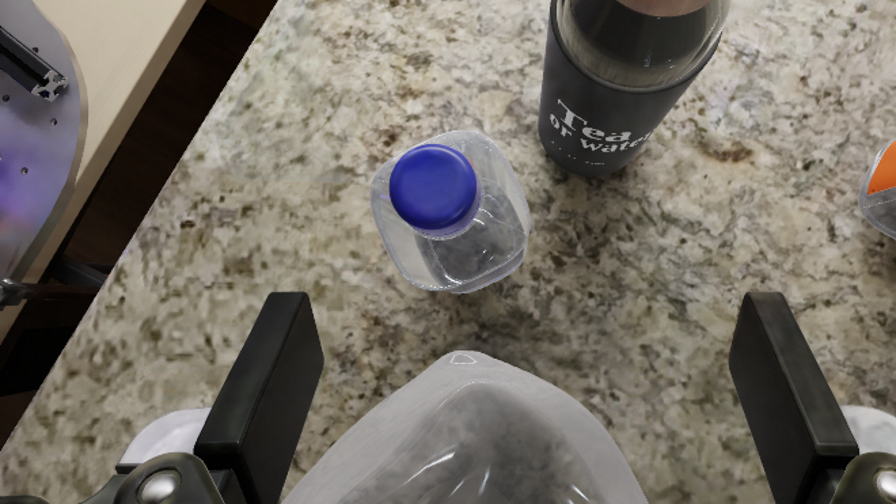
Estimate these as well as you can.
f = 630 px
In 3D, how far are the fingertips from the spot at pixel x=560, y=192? ~0.261 meters
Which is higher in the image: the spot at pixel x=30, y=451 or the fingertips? the fingertips
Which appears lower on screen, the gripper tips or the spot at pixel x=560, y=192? the gripper tips
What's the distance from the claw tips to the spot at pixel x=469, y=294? ~0.253 meters
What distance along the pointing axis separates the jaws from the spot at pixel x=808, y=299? ~0.185 meters
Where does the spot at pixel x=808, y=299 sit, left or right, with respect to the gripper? right
